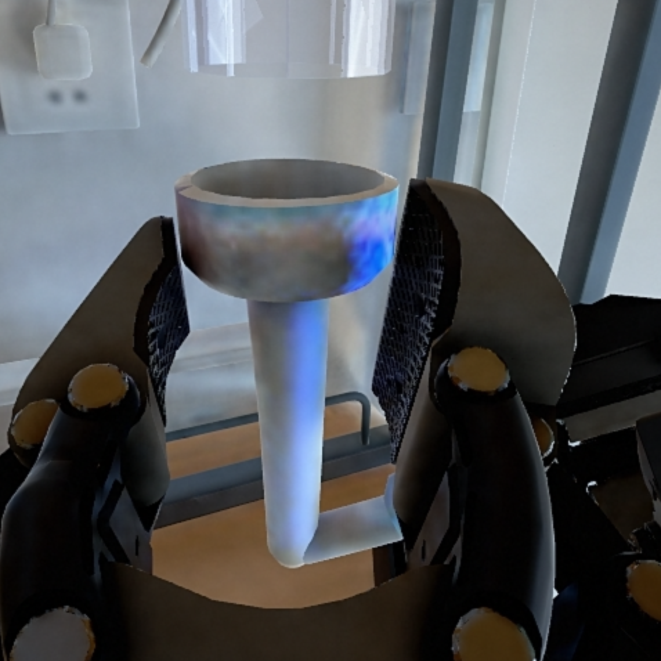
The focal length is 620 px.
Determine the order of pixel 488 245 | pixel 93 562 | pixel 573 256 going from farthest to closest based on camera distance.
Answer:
1. pixel 573 256
2. pixel 488 245
3. pixel 93 562

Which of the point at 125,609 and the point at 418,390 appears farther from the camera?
the point at 418,390

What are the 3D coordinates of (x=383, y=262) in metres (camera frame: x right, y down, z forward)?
(0.010, -0.013, 0.114)

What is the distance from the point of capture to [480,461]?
75mm

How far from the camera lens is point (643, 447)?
17.4 cm

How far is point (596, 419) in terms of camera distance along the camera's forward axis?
24.9 centimetres

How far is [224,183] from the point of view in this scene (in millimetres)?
129

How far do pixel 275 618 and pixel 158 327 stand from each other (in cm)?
5.7

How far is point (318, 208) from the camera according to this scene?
9.9 centimetres

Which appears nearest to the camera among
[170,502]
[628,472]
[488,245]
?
[488,245]

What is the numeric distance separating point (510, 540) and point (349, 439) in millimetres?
436

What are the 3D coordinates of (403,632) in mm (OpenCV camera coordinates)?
(8, 32, 68)

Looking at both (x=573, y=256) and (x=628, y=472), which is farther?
(x=573, y=256)

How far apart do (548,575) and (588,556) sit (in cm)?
2.5

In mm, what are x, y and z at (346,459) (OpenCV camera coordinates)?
(12, 99, 485)

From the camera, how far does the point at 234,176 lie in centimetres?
13.0

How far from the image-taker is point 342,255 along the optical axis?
0.10 meters

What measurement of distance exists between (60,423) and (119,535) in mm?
16

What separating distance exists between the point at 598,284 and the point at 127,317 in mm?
354

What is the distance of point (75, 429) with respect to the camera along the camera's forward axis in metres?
0.08

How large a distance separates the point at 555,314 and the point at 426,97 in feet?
1.46

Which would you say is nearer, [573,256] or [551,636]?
[551,636]

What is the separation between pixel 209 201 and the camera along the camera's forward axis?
0.10 meters
